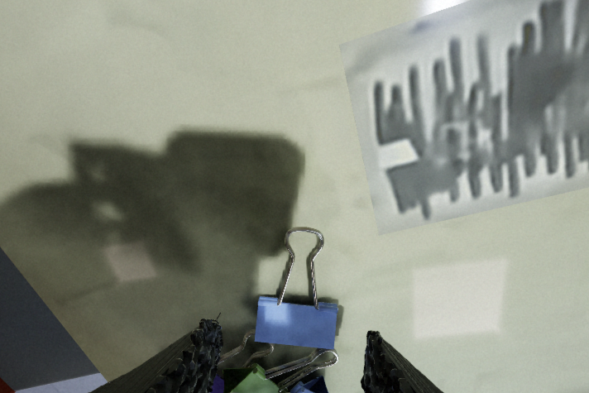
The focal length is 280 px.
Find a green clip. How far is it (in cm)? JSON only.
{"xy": [260, 385], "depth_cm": 12.4}
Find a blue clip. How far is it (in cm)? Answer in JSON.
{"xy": [276, 314], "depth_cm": 11.3}
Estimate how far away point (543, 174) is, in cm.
9.3
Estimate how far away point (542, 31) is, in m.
0.08
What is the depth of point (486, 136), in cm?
8.9
